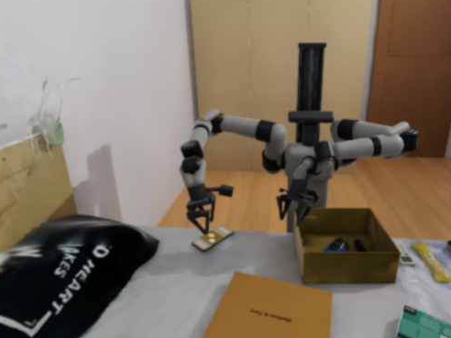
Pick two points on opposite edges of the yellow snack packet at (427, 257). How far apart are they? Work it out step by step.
Real span ≈ 17.0 cm
Edges: (416, 242), (446, 281)
Span in pixels = √((446 − 416)² + (281 − 242)²) = 49 px
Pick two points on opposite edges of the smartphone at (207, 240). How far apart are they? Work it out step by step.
Real span ≈ 15.0 cm
Edges: (196, 248), (229, 228)
Span in pixels = √((229 − 196)² + (248 − 228)²) = 39 px
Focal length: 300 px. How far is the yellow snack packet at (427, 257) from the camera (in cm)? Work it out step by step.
Distance = focal length × real span ÷ span in pixels = 300 × 17.0 ÷ 49 = 104.1 cm
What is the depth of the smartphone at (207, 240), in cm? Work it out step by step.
Distance = focal length × real span ÷ span in pixels = 300 × 15.0 ÷ 39 = 115.4 cm
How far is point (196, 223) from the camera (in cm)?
88.0
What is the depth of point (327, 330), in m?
0.714
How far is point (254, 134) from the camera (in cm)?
118.7
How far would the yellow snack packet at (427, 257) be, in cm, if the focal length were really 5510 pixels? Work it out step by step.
Distance = focal length × real span ÷ span in pixels = 5510 × 17.0 ÷ 49 = 1911.6 cm
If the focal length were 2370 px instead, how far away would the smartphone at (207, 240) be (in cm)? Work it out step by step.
Distance = focal length × real span ÷ span in pixels = 2370 × 15.0 ÷ 39 = 911.5 cm
